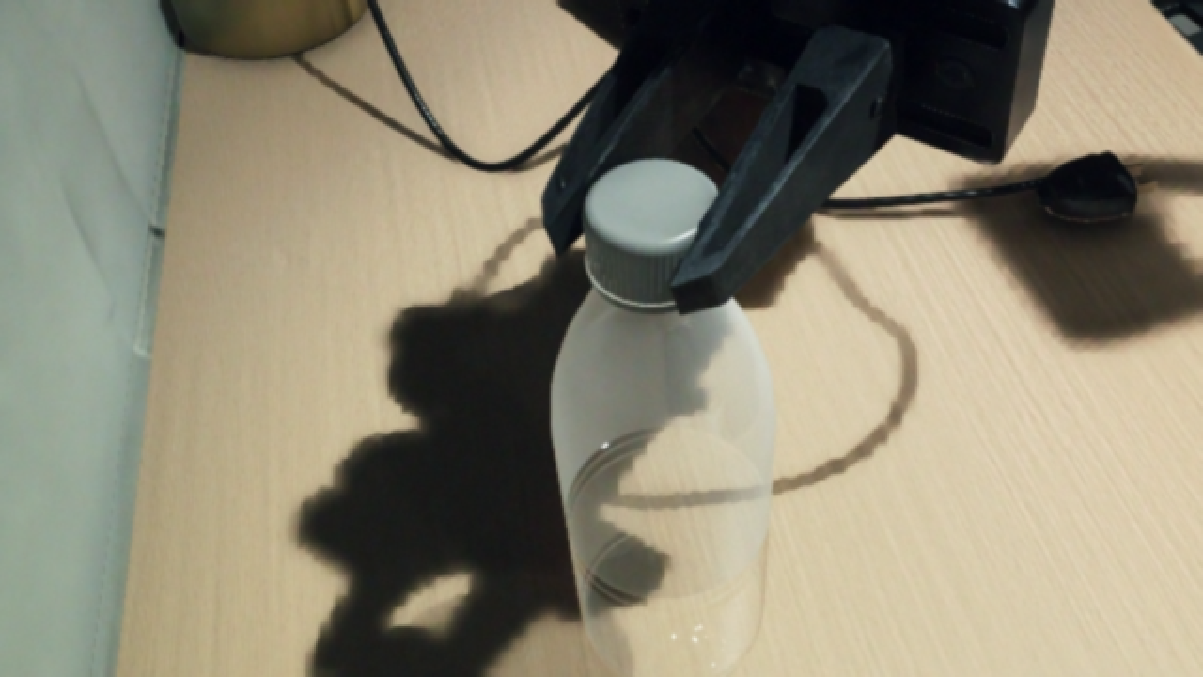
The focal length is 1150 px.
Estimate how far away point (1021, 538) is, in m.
0.427
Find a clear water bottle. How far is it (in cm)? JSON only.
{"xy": [649, 429], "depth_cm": 26.3}
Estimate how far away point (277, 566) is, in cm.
43.6
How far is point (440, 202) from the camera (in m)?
0.575
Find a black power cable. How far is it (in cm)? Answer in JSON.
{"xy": [1113, 187], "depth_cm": 52.6}
